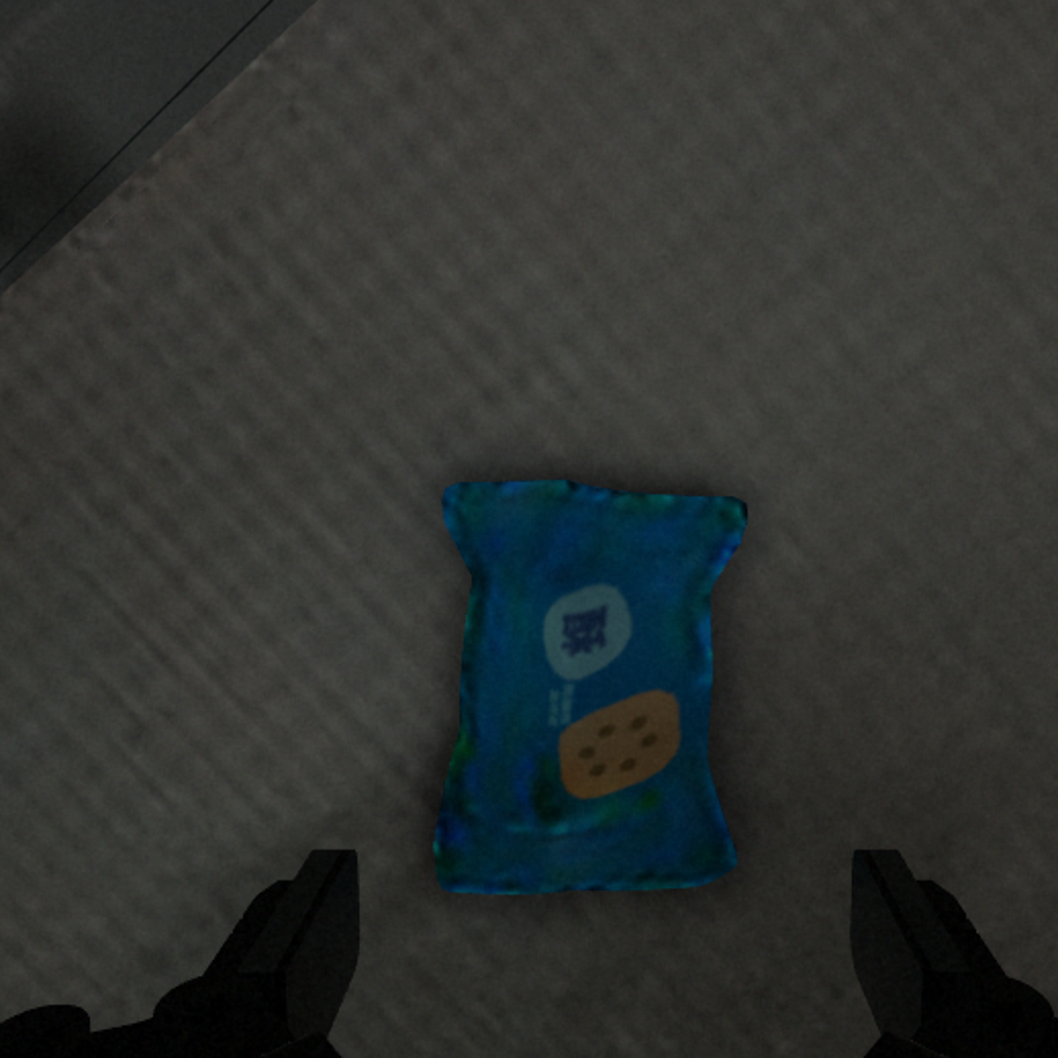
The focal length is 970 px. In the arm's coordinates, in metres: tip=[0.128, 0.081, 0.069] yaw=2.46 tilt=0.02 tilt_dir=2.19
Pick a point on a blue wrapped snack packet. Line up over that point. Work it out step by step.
Blue wrapped snack packet: at (619, 777)
Where the gripper would land: (602, 759)
Offset right in the picture: about 0.004 m
Offset up in the picture: about -0.005 m
Picture right, in the arm's axes = (cos(yaw), sin(yaw)) = (cos(2.46), sin(2.46)) = (-0.777, 0.630)
Picture up, in the arm's axes = (-sin(yaw), cos(yaw)) = (-0.630, -0.777)
Move = offset right * picture right + offset up * picture up = 0.004 * (-0.777, 0.630) + (-0.005) * (-0.630, -0.777) = (0.000, 0.006) m
Goal = tip + move = (0.128, 0.081) + (0.000, 0.006) = (0.128, 0.087) m
Length of the move = sqrt(0.000^2 + 0.006^2) = 0.006 m
Lined up before moving (within 0.02 m)? 0.006 < 0.02, so yes
